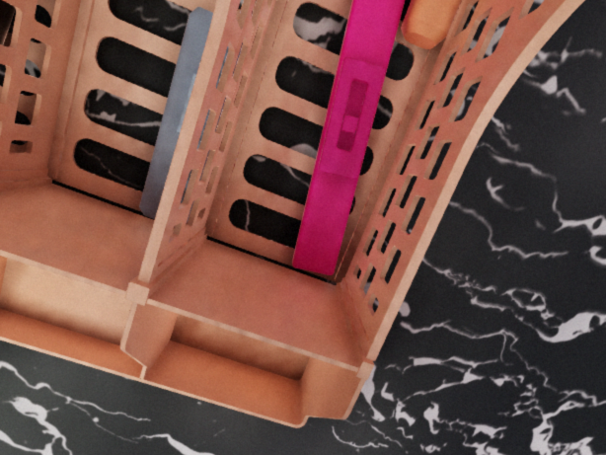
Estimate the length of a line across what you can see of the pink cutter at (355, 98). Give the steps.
Actual size ≈ 2.2 cm
Endpoints: (330, 92), (377, 104)
Size in the image = √((377 - 330)² + (104 - 92)²) = 49 px
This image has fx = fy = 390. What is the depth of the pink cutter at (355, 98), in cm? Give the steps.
Depth = focal length × actual size / size in the image = 390 × 2.2 / 49 = 17.5 cm
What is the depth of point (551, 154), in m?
0.206
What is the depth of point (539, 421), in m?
0.252
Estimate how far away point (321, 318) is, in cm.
16.4
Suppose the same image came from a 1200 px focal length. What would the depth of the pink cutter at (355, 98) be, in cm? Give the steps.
Depth = focal length × actual size / size in the image = 1200 × 2.2 / 49 = 53.9 cm
